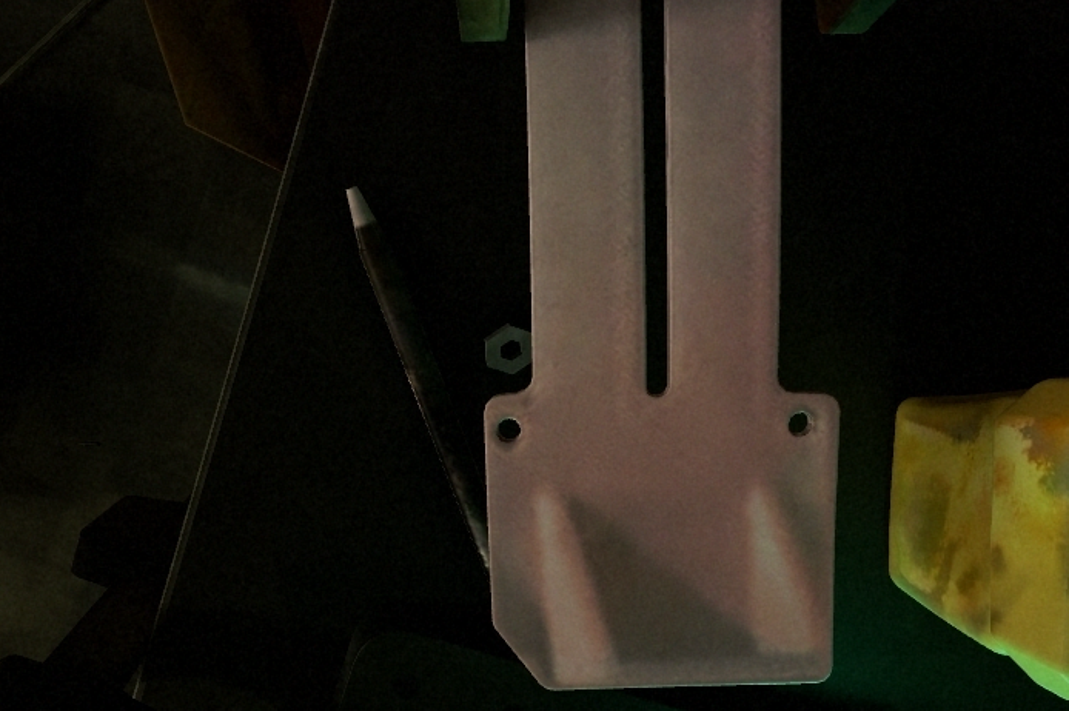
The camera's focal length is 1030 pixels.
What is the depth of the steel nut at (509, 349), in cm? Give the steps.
Actual size ≈ 1.1 cm
Endpoints: (509, 323), (509, 373)
Size in the image = 373 - 323 = 50 px
Distance from the camera = focal length * actual size / size in the image = 1030 * 1.1 / 50 = 22.7 cm
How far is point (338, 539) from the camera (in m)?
0.235
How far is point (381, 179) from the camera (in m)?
0.223
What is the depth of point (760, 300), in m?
0.166
